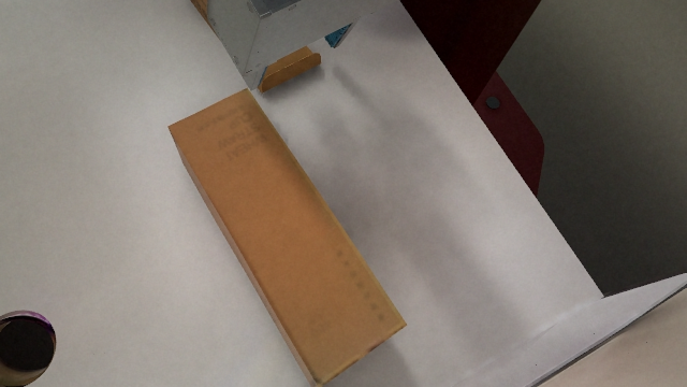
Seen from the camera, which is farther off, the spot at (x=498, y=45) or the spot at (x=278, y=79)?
the spot at (x=498, y=45)
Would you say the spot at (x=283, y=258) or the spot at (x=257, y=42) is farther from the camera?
the spot at (x=283, y=258)
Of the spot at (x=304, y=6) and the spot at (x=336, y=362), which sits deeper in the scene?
the spot at (x=336, y=362)
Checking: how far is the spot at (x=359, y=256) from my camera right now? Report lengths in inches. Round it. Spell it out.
twelve inches
